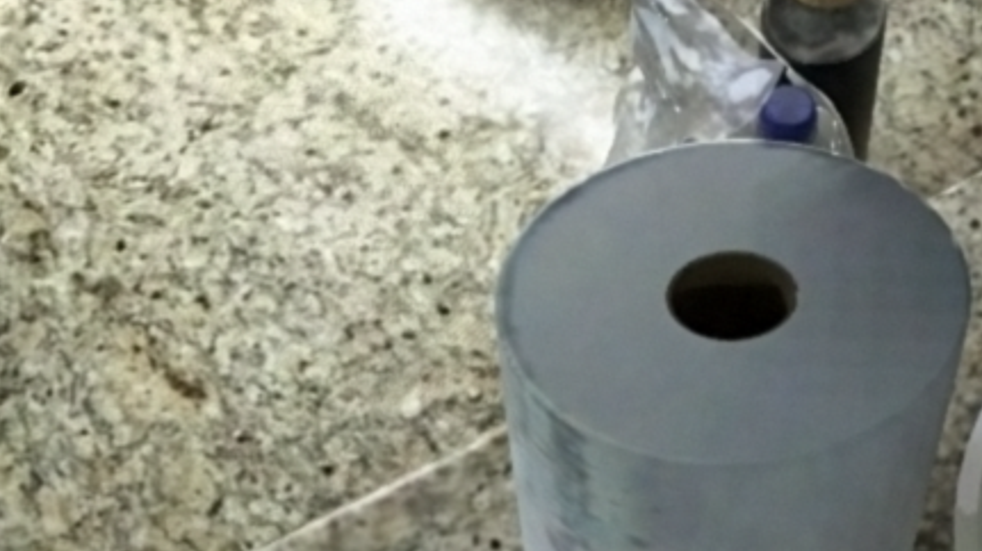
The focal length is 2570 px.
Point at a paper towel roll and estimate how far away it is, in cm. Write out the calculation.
Location: (693, 313)
Opposite edges: (505, 412), (947, 412)
Size in pixels = 947 − 505 = 442 px
Actual size ≈ 18.3 cm
Distance from the camera = focal length × actual size / size in pixels = 2570 × 18.3 / 442 = 106.4 cm
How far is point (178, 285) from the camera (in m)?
1.54
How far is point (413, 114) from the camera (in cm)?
158.5
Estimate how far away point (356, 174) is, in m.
1.57
